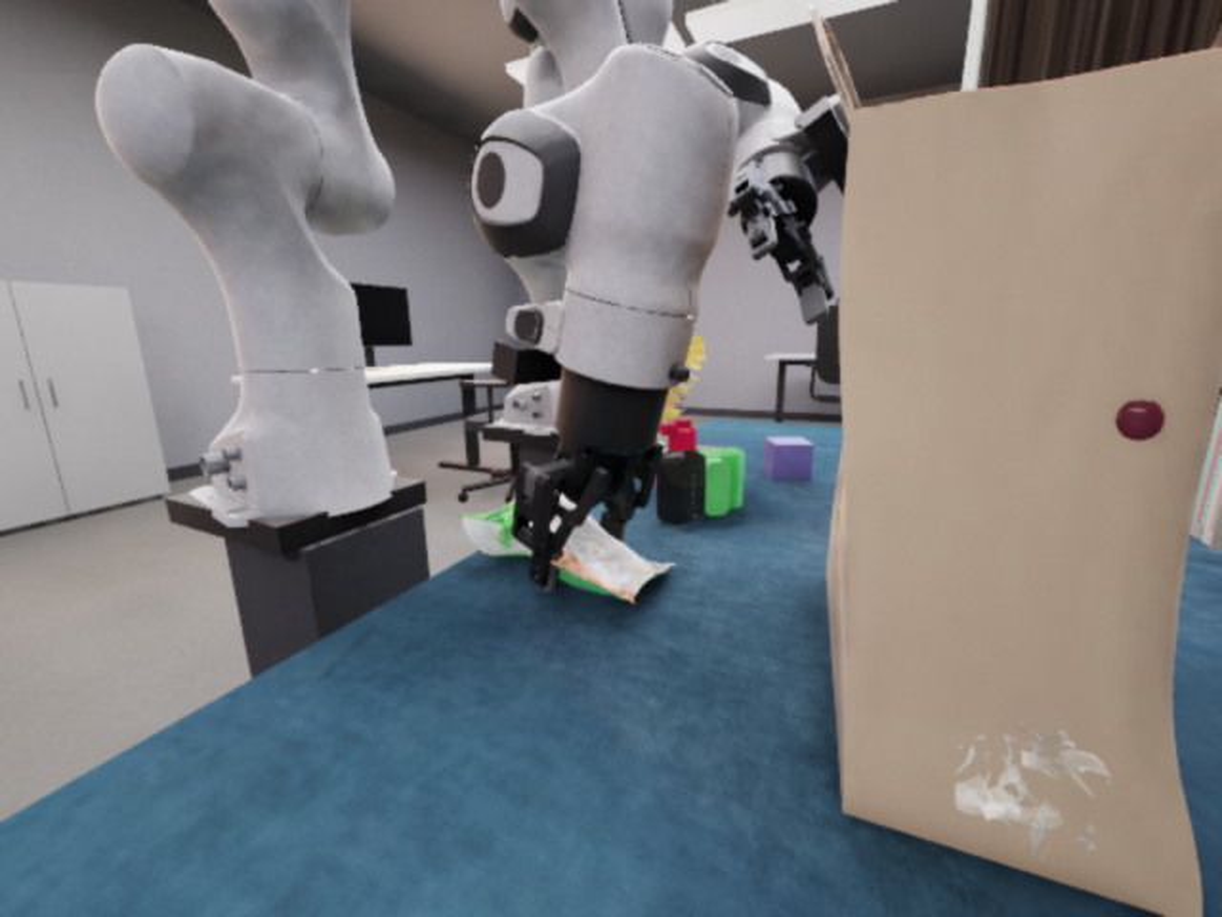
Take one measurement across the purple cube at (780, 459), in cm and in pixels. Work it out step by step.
Physical span ≈ 6.2 cm
Edges: (763, 459), (812, 459)
Apparent span = 812 - 763 = 49 px
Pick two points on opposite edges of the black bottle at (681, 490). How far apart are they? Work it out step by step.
Physical span ≈ 7.5 cm
Edges: (681, 450), (681, 525)
Apparent span = 525 - 450 = 75 px
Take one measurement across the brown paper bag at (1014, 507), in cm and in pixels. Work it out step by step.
Physical span ≈ 26.2 cm
Edges: (1014, 86), (1014, 867)
Apparent span = 867 - 86 = 781 px
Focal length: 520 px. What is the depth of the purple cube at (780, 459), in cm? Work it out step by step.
Depth = focal length · physical span / apparent span = 520 · 6.2 / 49 = 65.8 cm
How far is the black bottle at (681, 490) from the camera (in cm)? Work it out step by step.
Depth = focal length · physical span / apparent span = 520 · 7.5 / 75 = 52.0 cm
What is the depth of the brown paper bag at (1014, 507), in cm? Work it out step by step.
Depth = focal length · physical span / apparent span = 520 · 26.2 / 781 = 17.4 cm
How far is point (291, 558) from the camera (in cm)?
49.0
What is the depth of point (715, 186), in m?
0.285
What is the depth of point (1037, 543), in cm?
17.0
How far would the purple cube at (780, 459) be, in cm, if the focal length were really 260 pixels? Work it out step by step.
Depth = focal length · physical span / apparent span = 260 · 6.2 / 49 = 32.9 cm
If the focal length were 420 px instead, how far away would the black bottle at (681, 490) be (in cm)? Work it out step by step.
Depth = focal length · physical span / apparent span = 420 · 7.5 / 75 = 42.0 cm
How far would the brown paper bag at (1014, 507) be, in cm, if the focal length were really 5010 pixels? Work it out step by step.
Depth = focal length · physical span / apparent span = 5010 · 26.2 / 781 = 168.1 cm
